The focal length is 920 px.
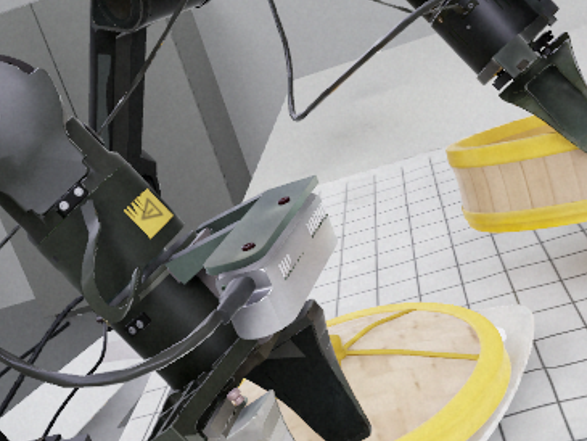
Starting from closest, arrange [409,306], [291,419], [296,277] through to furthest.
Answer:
[296,277] < [291,419] < [409,306]

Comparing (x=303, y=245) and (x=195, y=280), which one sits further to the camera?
(x=195, y=280)

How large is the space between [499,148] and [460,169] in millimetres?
57

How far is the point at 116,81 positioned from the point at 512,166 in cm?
41.6

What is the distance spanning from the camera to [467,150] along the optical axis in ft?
2.262

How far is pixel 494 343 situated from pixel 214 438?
0.288m

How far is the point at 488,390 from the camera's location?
57.6cm

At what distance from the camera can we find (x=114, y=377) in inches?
11.72

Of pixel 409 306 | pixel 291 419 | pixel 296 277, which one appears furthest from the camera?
pixel 409 306

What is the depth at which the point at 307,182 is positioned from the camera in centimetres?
40.0

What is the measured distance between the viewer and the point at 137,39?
88.7cm

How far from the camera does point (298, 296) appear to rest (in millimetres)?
345

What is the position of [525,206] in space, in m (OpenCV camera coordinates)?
(0.166, -0.010, 0.661)

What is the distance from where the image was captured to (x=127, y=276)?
40.0 centimetres

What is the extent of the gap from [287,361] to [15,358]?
0.169 metres

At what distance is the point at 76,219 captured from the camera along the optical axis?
39.5 centimetres

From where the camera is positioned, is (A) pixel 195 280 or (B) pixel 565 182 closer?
(A) pixel 195 280

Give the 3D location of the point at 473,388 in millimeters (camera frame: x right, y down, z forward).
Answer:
(113, 105, 576)

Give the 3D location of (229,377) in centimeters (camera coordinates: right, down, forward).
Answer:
(-2.8, 6.7, 39.5)

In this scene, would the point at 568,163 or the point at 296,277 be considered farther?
the point at 568,163

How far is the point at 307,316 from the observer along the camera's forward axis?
0.449m

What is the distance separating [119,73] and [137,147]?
104mm

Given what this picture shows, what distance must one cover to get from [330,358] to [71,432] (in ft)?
1.829
